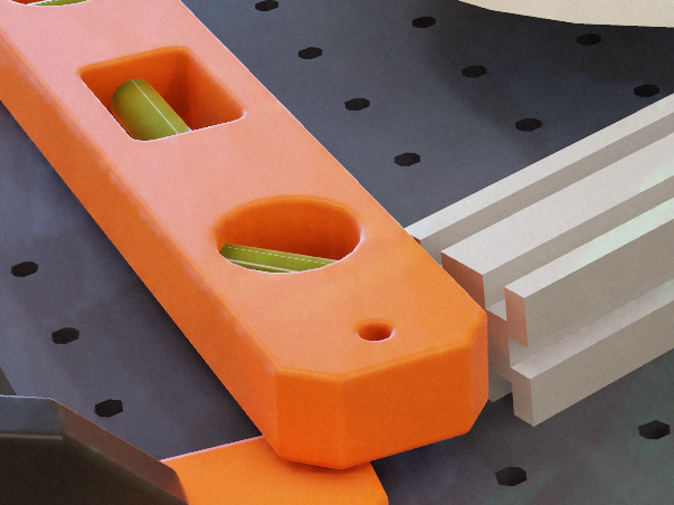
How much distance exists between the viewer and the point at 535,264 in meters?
0.45

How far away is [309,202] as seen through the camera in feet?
1.54

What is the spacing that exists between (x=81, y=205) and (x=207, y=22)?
0.07 meters

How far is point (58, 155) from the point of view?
1.675 feet

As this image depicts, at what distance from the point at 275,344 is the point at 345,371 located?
0.045ft

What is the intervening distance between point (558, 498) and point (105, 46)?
14.0 cm

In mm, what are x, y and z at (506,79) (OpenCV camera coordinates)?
(34, -34, 554)

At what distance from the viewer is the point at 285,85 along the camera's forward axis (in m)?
0.56

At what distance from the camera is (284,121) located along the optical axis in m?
0.49

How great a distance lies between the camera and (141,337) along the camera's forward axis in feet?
1.60

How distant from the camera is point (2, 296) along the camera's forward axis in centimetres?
50.3

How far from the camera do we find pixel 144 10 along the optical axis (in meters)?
0.54

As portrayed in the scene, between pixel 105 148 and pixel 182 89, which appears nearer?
pixel 105 148

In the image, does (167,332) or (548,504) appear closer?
(548,504)

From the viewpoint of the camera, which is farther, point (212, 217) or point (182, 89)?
point (182, 89)

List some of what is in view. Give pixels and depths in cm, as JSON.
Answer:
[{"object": "spirit level", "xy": [196, 212], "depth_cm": 46.6}]

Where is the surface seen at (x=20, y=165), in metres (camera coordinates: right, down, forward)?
(-0.061, -0.017, 0.543)

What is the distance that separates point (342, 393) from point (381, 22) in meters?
0.17
